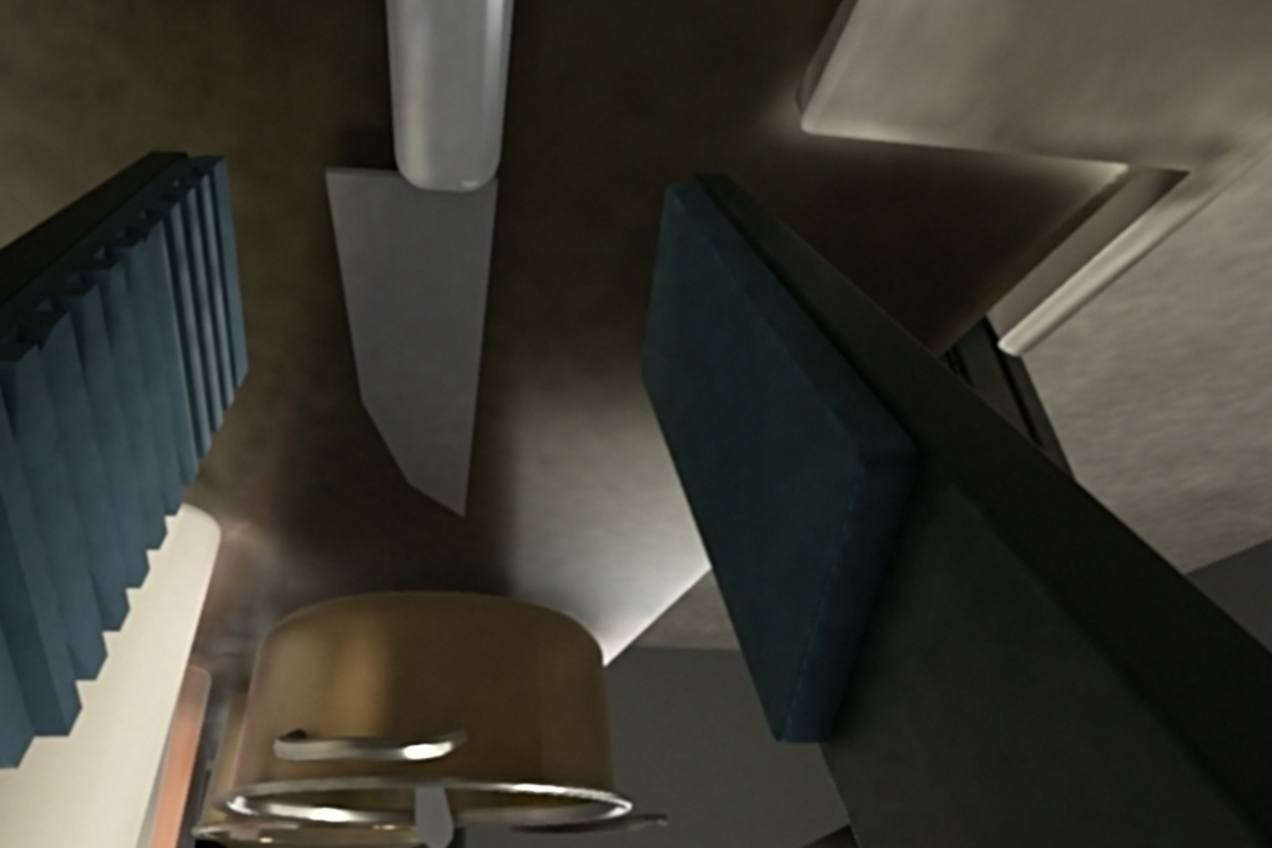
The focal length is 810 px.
How long do you think the small pot at (448, 685) is in centimeters?
roughly 17.6 centimetres
Quick check: width of the small pot at (448, 685) in centimeters?
roughly 8.3 centimetres
For this image, determine the depth of the small pot at (448, 685). (Unit: centimeters)
roughly 36.0 centimetres
